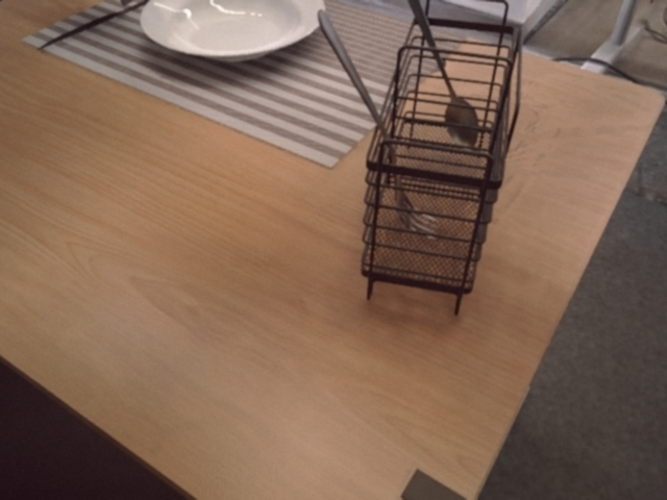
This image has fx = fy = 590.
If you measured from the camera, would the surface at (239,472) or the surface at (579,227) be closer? surface at (239,472)
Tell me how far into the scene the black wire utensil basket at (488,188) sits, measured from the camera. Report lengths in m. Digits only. 0.339
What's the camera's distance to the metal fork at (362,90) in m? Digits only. 0.348
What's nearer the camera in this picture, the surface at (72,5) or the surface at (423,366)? surface at (423,366)
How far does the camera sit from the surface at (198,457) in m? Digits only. 0.355
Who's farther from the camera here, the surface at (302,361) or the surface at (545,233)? surface at (545,233)
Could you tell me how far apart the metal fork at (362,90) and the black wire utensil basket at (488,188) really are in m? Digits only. 0.093
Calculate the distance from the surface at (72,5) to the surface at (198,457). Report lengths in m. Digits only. 0.672
